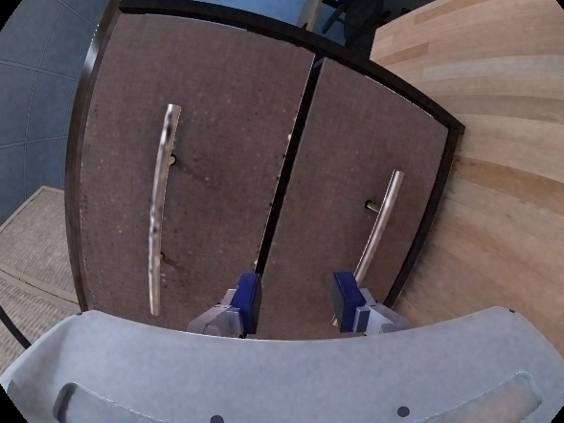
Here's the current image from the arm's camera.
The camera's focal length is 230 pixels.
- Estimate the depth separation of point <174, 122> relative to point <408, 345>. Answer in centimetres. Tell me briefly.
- 8.9 centimetres more distance.
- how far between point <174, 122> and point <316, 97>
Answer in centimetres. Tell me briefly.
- 12.9 centimetres
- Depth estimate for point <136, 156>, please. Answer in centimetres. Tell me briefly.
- The camera is 17.9 centimetres from point <136, 156>.
